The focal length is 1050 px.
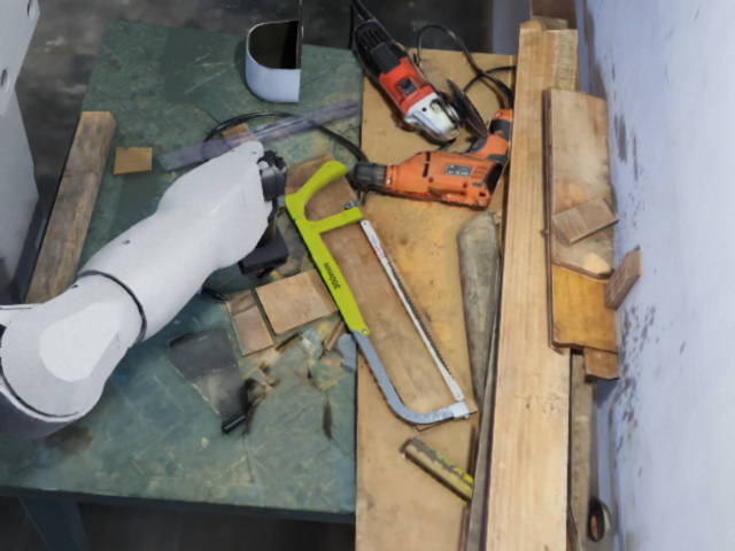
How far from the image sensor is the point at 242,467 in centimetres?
137.3

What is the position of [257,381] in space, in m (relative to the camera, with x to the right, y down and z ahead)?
(-0.151, 0.146, 1.440)

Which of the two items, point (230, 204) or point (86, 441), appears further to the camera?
point (86, 441)

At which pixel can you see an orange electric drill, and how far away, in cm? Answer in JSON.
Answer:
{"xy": [416, 178], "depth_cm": 158.6}

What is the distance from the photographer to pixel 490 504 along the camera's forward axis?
1.298 m

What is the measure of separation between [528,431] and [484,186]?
0.410 meters

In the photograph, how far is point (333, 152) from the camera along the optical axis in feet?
5.459

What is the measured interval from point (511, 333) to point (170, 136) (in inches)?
24.66

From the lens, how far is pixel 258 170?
1263 mm

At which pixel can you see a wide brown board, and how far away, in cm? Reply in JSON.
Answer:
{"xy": [355, 262], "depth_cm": 154.7}

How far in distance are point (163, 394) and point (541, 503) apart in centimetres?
52.0

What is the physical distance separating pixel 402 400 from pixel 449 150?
0.455 meters

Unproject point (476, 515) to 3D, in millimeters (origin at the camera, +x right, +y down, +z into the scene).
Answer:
(135, 300, 1303)

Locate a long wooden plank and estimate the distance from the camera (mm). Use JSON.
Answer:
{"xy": [484, 464], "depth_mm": 1340}

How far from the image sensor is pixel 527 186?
1565 millimetres

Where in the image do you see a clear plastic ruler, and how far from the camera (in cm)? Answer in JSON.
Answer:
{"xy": [319, 118], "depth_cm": 168.3}

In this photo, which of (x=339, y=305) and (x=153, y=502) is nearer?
(x=153, y=502)

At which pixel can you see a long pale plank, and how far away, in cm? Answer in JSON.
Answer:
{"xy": [520, 386], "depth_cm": 138.8}

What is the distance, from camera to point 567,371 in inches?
55.29

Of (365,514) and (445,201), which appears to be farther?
(445,201)

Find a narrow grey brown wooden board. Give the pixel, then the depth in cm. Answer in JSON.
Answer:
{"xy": [67, 255], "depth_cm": 148.0}

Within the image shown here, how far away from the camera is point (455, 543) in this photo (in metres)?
1.347

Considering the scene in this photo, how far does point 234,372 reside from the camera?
1.441 meters
